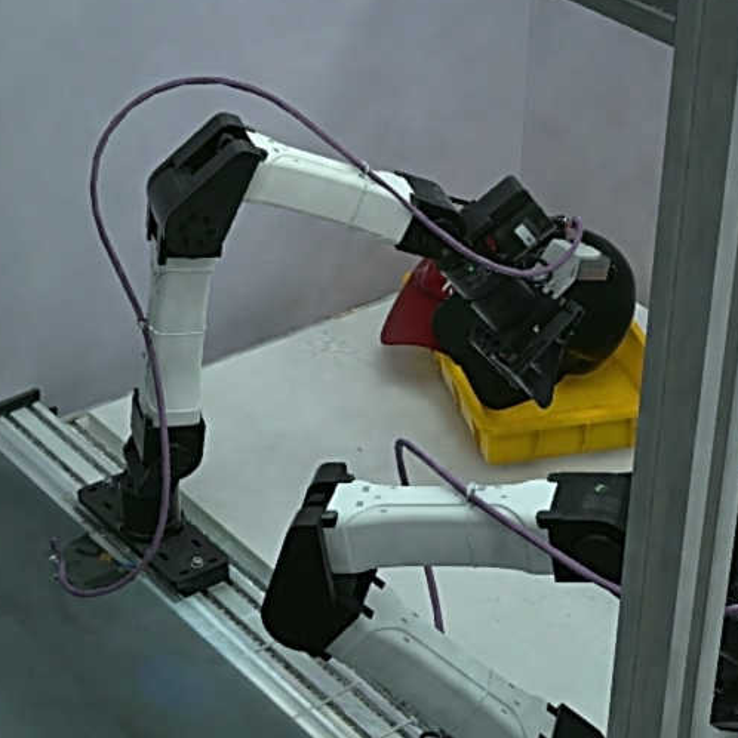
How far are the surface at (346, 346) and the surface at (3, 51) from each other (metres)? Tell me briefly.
Estimated: 0.58 m.
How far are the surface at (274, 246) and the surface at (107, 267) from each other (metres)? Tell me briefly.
Estimated: 0.24 m.
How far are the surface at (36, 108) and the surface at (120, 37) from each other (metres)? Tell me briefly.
Estimated: 0.12 m.
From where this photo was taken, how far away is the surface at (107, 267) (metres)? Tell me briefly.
Somewhere near 2.38 m.
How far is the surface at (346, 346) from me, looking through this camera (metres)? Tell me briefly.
Looks like 2.50 m.
